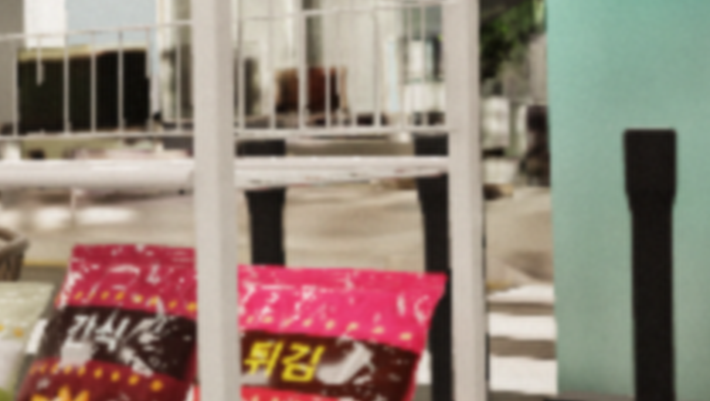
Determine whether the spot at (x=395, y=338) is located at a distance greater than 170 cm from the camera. no
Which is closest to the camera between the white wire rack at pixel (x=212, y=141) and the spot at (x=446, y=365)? white wire rack at pixel (x=212, y=141)
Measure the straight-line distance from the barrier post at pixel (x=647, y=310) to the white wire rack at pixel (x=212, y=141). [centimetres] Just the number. 148.5
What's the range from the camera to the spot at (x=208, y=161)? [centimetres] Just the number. 71.8
